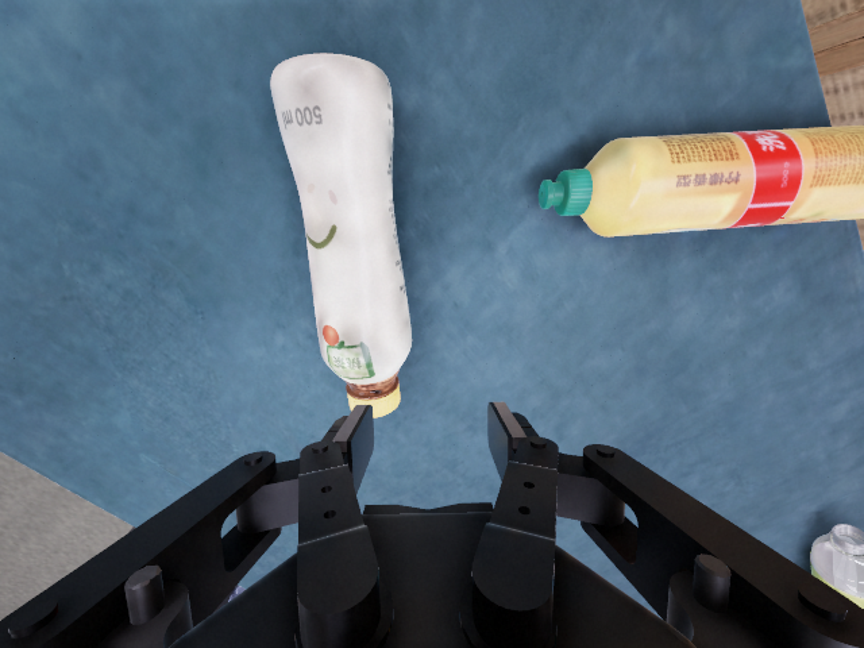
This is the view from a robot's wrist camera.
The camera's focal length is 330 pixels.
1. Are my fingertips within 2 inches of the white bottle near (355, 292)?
no
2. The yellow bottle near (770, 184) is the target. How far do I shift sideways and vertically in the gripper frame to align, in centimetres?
right by 20 and up by 12
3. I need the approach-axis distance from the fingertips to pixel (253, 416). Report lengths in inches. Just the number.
6
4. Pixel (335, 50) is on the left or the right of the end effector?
left
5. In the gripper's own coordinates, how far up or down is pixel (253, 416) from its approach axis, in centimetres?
down by 6
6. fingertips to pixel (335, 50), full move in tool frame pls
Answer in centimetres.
left by 6, up by 21 and forward by 9
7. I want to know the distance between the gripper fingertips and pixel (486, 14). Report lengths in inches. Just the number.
10
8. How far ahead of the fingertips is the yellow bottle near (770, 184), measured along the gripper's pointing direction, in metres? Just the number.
0.06
